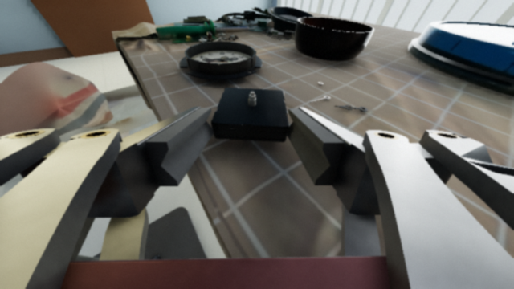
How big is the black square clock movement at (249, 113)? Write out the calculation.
Actual size: about 5.5 cm
Opposite edges: (214, 112), (287, 116)
Size in pixels = sqrt((287 - 214)^2 + (116 - 112)^2) = 73 px
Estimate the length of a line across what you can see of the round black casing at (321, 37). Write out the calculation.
Actual size: about 12.3 cm
Opposite edges: (294, 34), (366, 44)
Size in pixels = sqrt((366 - 294)^2 + (44 - 34)^2) = 73 px
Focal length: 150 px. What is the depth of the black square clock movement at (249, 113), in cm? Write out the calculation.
Distance = focal length * actual size / size in pixels = 150 * 5.5 / 73 = 11.3 cm
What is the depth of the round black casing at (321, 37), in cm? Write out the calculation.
Distance = focal length * actual size / size in pixels = 150 * 12.3 / 73 = 25.3 cm
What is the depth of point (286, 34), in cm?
37.4
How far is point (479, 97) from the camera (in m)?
0.21
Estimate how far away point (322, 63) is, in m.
0.27
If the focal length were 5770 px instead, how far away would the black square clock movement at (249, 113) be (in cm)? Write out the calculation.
Distance = focal length * actual size / size in pixels = 5770 * 5.5 / 73 = 434.7 cm
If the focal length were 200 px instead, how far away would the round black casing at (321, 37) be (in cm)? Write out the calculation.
Distance = focal length * actual size / size in pixels = 200 * 12.3 / 73 = 33.7 cm
